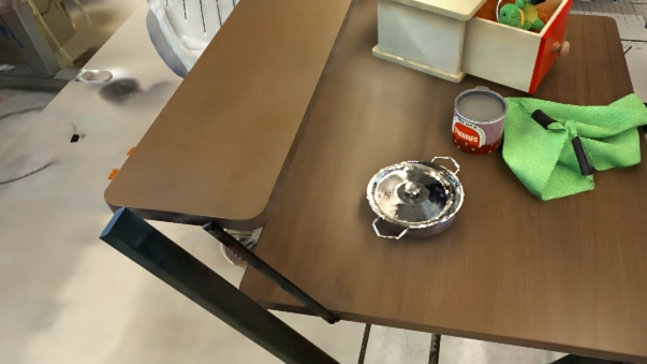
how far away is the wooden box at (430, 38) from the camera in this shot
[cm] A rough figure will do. 74
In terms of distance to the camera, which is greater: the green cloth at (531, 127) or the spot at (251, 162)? green cloth at (531, 127)
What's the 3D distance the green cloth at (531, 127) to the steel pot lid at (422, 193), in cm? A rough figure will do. 19
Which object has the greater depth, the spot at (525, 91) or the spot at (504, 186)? spot at (525, 91)
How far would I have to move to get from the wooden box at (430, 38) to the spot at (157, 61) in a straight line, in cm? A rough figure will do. 162
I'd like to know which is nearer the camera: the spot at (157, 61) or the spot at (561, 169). spot at (561, 169)
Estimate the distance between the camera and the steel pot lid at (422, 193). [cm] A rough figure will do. 57
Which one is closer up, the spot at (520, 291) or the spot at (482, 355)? spot at (520, 291)
